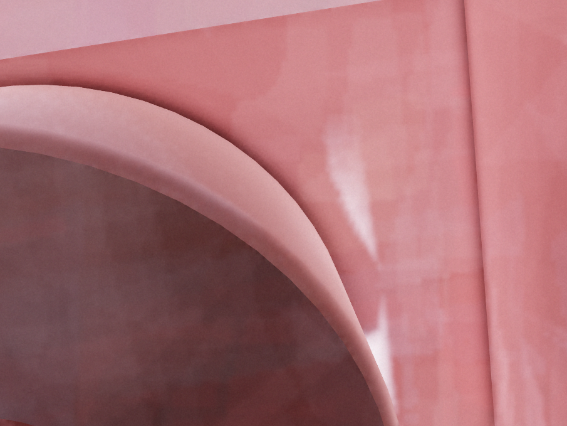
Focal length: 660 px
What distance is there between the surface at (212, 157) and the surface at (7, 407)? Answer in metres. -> Estimated: 0.041 metres.
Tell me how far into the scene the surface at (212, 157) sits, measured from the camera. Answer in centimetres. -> Looks like 9.3 centimetres.
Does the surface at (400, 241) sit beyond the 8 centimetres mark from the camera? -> yes
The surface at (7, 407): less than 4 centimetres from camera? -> no
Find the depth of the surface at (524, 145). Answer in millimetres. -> Approximately 99 millimetres.
